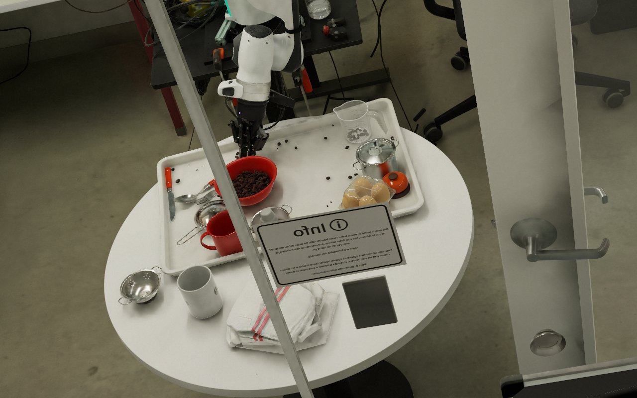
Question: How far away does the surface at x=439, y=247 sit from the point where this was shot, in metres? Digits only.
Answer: 2.46

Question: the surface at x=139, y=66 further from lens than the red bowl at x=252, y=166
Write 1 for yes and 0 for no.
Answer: 1

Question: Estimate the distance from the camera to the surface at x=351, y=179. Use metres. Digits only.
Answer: 2.69

